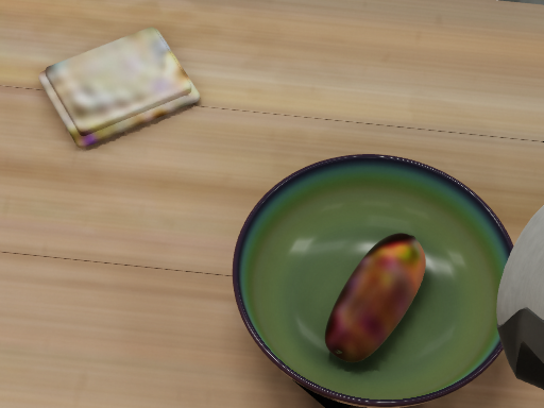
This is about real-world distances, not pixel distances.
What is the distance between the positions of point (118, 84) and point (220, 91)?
0.275 feet

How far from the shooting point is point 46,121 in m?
1.104

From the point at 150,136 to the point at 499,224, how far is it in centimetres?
29.3

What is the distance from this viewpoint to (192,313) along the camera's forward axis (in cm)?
101.6

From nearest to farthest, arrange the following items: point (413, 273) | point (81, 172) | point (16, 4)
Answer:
point (413, 273), point (81, 172), point (16, 4)

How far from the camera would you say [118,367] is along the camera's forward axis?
990 millimetres

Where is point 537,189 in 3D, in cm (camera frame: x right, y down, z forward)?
(20.7, -1.1, 108.8)

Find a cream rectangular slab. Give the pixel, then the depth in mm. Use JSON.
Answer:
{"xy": [121, 90], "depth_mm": 1098}

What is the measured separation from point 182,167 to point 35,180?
11.3 cm

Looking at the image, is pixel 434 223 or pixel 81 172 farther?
pixel 81 172

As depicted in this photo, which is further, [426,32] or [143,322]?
[426,32]

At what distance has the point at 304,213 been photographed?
1.007 metres

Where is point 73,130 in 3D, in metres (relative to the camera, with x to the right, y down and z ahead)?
(-0.155, -0.058, 1.087)

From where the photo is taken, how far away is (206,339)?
3.298ft

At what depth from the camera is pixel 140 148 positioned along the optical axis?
109.4 centimetres

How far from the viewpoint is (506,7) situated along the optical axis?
1.189 meters

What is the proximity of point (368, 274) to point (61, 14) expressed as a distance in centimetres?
38.1

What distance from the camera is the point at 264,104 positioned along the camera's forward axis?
1122 mm
